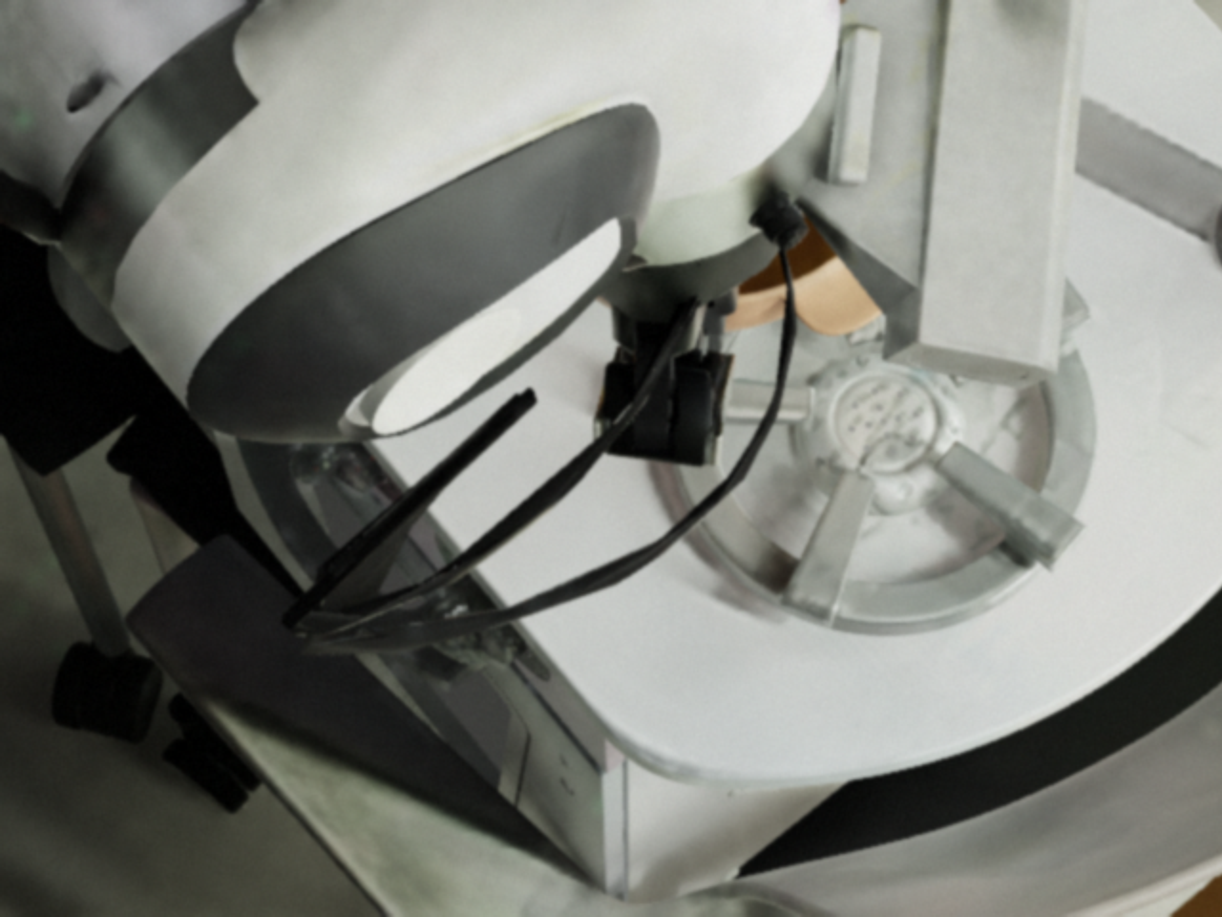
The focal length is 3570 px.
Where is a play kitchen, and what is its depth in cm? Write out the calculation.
Location: (904, 434)
Edge pixels: (868, 353), (969, 619)
Size in pixels = √((969 − 868)² + (619 − 353)²) = 285 px
Actual size ≈ 9.1 cm
Depth = focal length × actual size ÷ size in pixels = 3570 × 9.1 ÷ 285 = 114.0 cm
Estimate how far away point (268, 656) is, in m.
1.33
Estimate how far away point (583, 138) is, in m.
0.70
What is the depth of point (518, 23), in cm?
67.8
